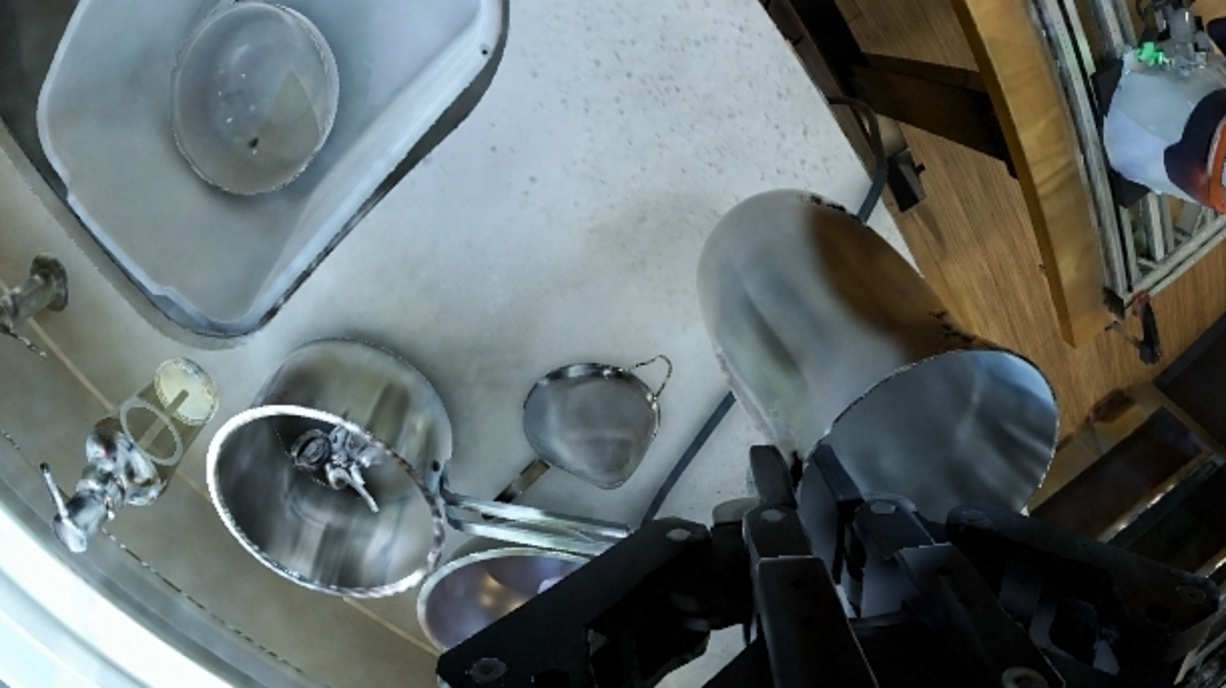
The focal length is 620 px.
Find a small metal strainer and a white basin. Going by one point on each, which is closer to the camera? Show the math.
Small metal strainer: pixel (617, 412), depth: about 43.0 cm
White basin: pixel (109, 155), depth: about 35.2 cm
Compare the depths: 35.2 < 43.0
Answer: white basin
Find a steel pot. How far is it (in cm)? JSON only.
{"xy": [253, 450], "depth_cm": 38.6}
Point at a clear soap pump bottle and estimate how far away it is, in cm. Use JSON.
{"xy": [185, 408], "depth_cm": 35.4}
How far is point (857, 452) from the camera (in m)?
0.223
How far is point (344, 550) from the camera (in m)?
0.415
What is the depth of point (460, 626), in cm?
50.5
